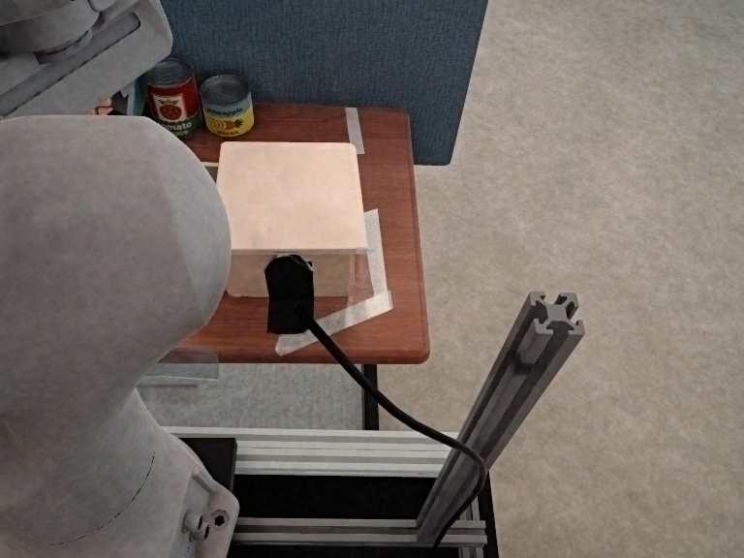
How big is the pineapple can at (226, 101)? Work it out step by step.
True size ~ 8.2 cm
Edges: (223, 74), (230, 137)
Size in pixels = sqrt((230 - 223)**2 + (137 - 74)**2) = 63 px
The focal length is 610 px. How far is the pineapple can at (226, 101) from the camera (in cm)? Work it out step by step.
Distance = focal length * true size / size in pixels = 610 * 8.2 / 63 = 79.4 cm
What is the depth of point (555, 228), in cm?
163.5
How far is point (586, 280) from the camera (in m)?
1.541
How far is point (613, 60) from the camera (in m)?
2.093
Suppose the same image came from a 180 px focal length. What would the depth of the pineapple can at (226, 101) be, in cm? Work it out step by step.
Distance = focal length * true size / size in pixels = 180 * 8.2 / 63 = 23.4 cm
